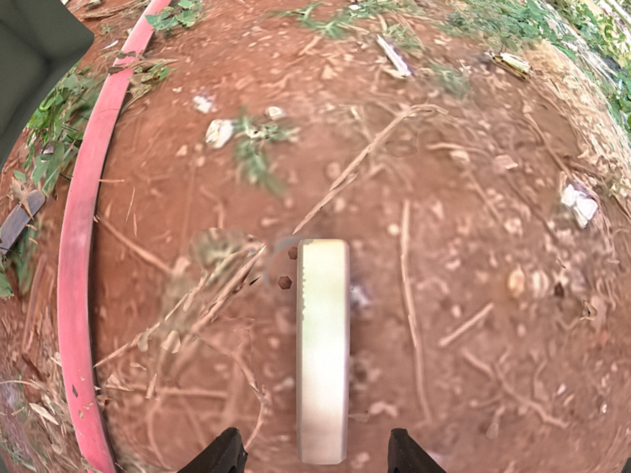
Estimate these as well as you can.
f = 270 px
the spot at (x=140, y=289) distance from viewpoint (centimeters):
15.7
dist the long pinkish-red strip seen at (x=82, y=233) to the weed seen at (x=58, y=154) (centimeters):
7.4
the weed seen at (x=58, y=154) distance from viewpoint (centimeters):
14.6
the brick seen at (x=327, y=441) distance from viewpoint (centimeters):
9.7
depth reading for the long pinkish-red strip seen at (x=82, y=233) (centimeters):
15.5
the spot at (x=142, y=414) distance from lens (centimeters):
13.3
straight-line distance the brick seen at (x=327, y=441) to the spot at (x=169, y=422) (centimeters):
11.2
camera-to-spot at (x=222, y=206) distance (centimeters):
16.6
